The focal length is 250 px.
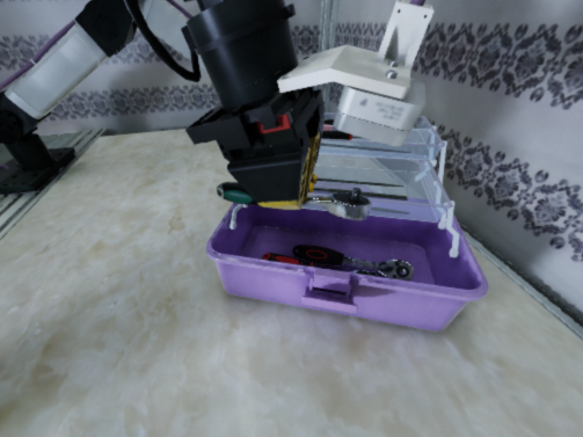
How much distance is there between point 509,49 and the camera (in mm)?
362

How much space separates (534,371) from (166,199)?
21.52 inches

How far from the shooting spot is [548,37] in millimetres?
322

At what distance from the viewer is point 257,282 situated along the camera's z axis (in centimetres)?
26.3

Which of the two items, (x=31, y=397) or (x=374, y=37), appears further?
(x=374, y=37)

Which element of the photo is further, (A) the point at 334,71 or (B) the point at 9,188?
(B) the point at 9,188

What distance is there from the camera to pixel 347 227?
37.6 centimetres

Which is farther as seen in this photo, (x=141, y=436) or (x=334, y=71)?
(x=141, y=436)

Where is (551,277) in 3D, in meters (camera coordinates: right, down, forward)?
(0.318, 0.077, 0.324)

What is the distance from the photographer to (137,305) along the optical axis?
27.7 cm

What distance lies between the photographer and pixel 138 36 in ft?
2.37

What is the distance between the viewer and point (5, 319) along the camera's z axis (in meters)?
0.26

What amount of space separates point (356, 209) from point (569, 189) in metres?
0.28

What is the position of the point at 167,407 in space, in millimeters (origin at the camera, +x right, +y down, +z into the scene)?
(-109, 166, 195)

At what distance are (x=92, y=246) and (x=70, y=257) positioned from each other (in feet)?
0.10

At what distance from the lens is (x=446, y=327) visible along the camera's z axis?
0.27 m

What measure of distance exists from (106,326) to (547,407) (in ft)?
1.39
